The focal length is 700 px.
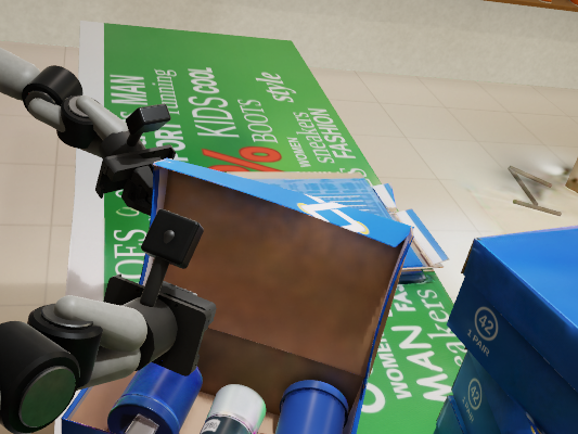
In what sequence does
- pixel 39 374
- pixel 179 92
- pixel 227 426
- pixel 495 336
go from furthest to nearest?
pixel 179 92 > pixel 227 426 > pixel 495 336 > pixel 39 374

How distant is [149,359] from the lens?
0.603 meters

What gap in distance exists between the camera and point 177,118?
1.681 meters

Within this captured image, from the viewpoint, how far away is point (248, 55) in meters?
2.128

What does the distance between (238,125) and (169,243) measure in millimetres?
1118

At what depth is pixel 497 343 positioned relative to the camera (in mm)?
732

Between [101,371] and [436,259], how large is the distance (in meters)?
0.859

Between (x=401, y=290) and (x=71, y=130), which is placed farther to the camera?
(x=401, y=290)

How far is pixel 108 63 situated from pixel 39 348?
152.5cm

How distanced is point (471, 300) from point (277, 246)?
23.9cm

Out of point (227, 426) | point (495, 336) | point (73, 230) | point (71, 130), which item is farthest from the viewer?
point (73, 230)

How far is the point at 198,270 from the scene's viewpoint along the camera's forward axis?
0.882 m

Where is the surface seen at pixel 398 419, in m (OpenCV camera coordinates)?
(0.156, 0.288, 0.994)

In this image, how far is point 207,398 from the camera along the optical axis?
0.963 metres

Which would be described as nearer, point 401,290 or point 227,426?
point 227,426

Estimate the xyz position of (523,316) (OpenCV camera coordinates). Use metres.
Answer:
(0.231, 0.098, 0.689)

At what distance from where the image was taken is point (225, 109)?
1775 millimetres

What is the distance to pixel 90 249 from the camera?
3.941 ft

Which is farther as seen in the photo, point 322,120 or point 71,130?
point 322,120

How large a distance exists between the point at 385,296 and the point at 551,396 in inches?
8.93

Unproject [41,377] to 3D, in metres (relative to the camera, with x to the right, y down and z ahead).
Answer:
(-0.167, 0.108, 0.476)

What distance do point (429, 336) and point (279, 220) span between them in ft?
1.450

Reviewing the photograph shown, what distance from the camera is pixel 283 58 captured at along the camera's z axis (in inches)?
85.25
